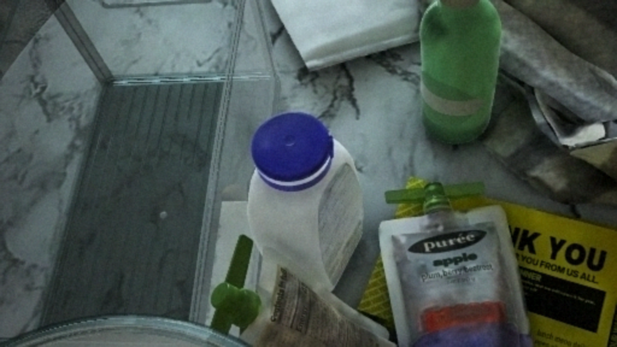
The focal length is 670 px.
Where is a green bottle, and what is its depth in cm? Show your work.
Position in the image: (454, 118)
Opposite edges: (420, 71), (497, 71)
Span in pixels = 497 - 420 = 77 px
True span ≈ 4.7 cm
Depth = focal length × true span / span in pixels = 670 × 4.7 / 77 = 40.9 cm
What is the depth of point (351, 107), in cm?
49.8
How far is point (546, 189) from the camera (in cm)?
44.0
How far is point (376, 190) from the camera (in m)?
0.461
